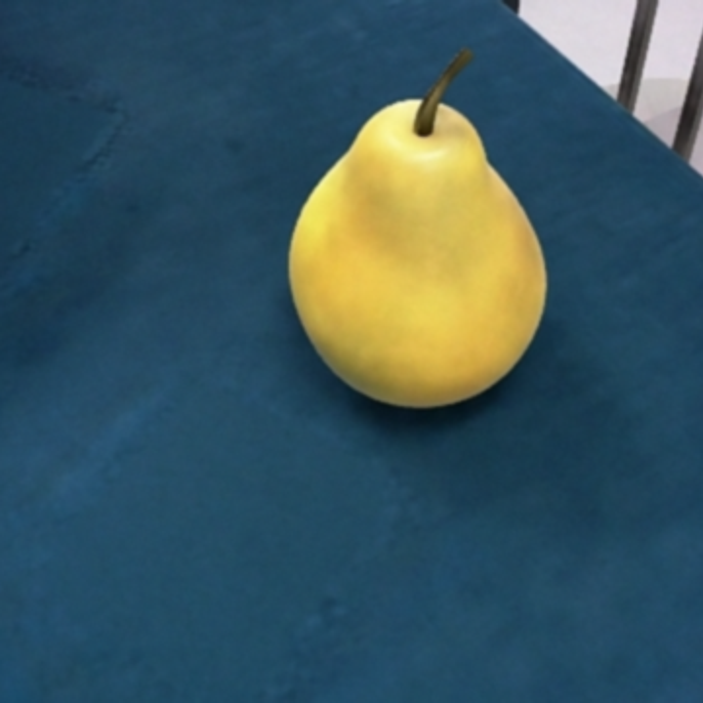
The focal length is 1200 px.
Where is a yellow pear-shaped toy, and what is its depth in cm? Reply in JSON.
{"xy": [407, 213], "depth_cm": 28.8}
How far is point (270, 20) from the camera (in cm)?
48.1
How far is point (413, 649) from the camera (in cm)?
31.0
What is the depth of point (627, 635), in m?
0.31
